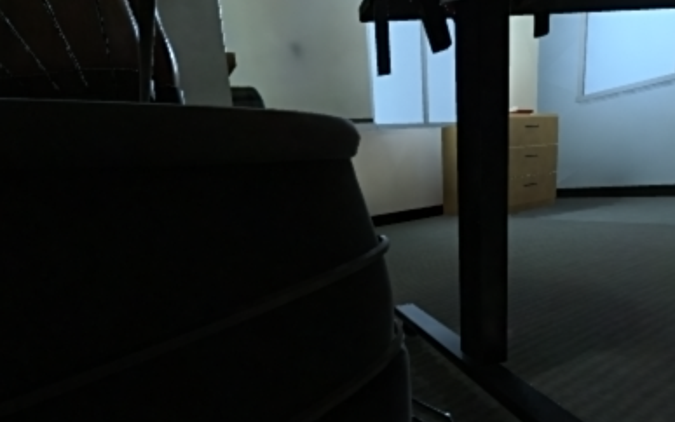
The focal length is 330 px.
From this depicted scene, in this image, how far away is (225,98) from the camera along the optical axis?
0.673m

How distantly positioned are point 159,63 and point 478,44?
45.0 centimetres

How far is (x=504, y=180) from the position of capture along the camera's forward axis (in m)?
0.554

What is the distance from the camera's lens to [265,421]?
0.182 feet

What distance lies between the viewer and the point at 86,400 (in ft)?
0.123

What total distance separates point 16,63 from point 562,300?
1264mm

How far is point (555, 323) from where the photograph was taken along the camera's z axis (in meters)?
0.869

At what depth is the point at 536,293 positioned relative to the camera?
1.081 meters

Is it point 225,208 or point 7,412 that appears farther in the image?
point 225,208

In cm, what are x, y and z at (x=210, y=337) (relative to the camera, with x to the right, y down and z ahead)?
(-2.1, 2.1, 4.9)

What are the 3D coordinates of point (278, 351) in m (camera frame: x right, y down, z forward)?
(-0.012, 0.026, 0.057)

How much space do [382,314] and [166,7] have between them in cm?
73.9

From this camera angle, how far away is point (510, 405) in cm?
48.0

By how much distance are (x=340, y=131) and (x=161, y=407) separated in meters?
0.059

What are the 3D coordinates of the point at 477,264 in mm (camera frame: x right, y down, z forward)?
(217, 95, 561)

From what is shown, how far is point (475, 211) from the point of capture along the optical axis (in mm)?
558

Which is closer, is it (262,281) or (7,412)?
(7,412)

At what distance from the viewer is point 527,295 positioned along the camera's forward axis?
1.070 meters

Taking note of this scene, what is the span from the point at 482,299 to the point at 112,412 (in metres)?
0.591
